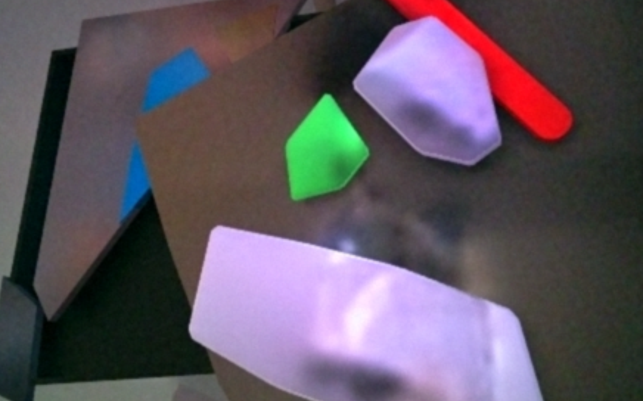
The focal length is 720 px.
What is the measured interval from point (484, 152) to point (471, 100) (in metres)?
0.031

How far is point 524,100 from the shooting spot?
434mm

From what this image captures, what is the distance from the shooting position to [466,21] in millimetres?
450

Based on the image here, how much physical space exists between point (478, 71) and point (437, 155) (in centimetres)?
5.5

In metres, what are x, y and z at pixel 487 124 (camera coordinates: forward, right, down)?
(0.417, 0.096, -0.044)

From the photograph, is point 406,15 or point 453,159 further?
point 406,15

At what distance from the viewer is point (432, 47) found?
0.426 m

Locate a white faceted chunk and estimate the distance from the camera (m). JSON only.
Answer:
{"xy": [432, 89], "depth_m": 0.421}

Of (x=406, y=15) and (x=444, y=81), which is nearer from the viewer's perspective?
(x=444, y=81)

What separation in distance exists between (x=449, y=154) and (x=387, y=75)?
2.36 inches

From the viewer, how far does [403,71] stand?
428mm

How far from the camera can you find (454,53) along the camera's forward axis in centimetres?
42.4

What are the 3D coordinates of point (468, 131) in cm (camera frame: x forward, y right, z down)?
(41.7, 8.5, -4.0)

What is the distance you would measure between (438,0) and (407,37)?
0.138 feet

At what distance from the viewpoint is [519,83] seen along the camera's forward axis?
437 millimetres

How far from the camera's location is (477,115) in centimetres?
41.7

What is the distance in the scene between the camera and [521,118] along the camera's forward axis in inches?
17.03
